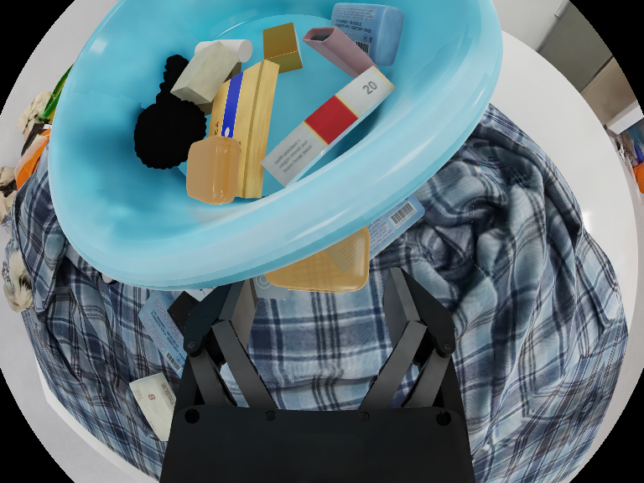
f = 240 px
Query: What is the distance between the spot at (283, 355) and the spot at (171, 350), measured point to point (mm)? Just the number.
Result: 99
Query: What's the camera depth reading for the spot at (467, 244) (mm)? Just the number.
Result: 153
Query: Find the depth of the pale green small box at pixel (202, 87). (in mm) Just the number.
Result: 138
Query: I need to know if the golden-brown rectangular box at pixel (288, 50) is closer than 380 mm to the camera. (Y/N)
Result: Y
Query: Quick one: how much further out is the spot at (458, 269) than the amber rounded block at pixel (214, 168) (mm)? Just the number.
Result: 28
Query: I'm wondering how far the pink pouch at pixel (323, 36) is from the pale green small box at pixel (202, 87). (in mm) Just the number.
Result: 96
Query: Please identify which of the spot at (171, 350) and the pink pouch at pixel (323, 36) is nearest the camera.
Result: pink pouch at pixel (323, 36)
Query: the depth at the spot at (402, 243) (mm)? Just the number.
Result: 168
